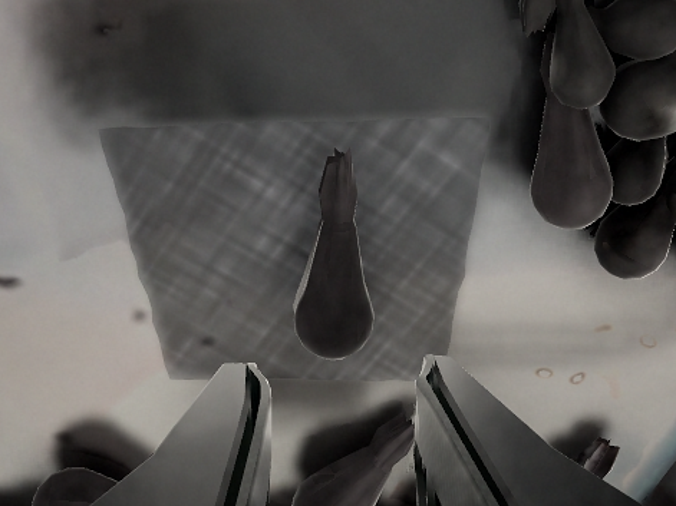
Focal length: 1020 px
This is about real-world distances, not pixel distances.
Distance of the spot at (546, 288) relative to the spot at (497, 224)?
14 millimetres

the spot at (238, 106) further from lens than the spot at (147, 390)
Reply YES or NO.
NO

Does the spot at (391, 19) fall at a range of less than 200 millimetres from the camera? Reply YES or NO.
YES

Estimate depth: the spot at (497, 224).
151 millimetres

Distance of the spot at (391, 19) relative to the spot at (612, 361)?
67 millimetres

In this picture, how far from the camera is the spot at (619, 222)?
143 millimetres

